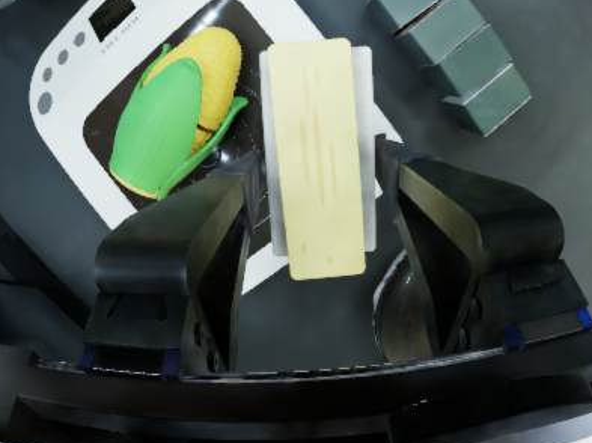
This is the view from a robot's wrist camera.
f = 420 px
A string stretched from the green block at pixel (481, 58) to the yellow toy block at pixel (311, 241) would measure 12.8 centimeters.
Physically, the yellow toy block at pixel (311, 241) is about 7.5 centimeters in length.
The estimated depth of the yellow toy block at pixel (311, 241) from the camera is 13.1 centimeters.
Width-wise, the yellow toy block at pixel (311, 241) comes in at 2.5 centimeters.
